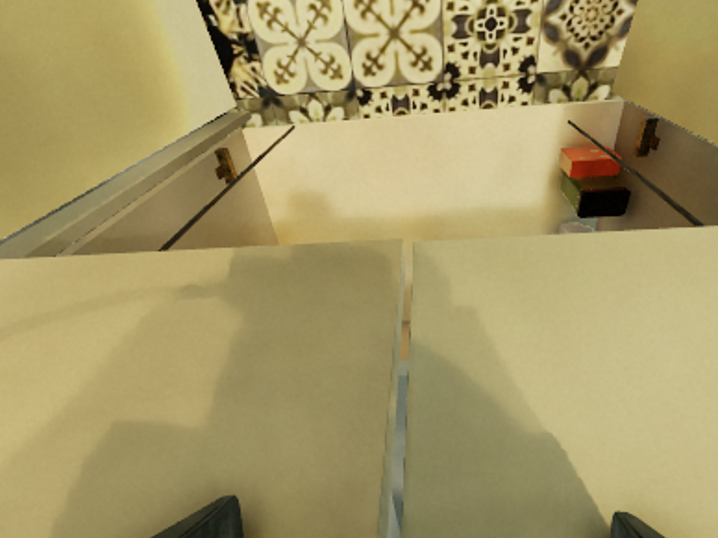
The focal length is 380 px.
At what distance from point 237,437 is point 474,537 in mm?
69

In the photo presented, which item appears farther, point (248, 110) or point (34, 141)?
point (248, 110)

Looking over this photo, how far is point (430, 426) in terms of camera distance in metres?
0.108

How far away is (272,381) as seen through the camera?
0.426 ft

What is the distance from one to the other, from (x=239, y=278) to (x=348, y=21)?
2.644 feet

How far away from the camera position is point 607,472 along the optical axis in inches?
3.45

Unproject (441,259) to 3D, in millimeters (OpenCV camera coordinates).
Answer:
(41, -4, 175)

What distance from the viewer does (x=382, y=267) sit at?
0.174 metres

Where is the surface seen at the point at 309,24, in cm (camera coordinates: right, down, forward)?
(-8.9, -51.0, 81.9)

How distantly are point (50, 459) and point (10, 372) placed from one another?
0.180 feet

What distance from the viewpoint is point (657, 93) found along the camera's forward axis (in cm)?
55.6

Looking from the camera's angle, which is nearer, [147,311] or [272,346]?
[272,346]

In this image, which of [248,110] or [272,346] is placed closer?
[272,346]

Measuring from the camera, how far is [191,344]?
15.3 centimetres

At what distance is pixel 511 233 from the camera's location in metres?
0.904

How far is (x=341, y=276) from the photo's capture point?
173 millimetres

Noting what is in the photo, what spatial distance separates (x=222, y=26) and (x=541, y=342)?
38.00 inches

